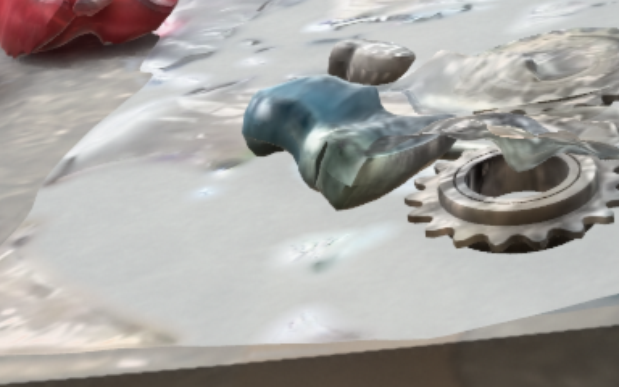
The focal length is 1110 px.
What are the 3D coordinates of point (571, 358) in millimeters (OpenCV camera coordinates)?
(72, 45, 300)

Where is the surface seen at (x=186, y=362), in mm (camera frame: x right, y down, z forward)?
(-37, 51, 333)

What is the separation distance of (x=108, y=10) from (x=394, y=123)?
0.25m

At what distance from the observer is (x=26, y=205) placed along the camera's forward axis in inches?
18.00

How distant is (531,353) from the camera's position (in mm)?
305

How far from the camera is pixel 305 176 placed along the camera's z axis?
1.361 ft

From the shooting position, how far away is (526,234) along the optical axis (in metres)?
0.34

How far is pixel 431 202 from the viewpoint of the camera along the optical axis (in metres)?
0.37

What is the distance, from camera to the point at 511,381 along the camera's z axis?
0.970ft

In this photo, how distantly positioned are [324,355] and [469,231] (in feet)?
0.21

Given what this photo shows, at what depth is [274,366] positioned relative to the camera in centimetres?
32.2

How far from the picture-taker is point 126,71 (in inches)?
23.02
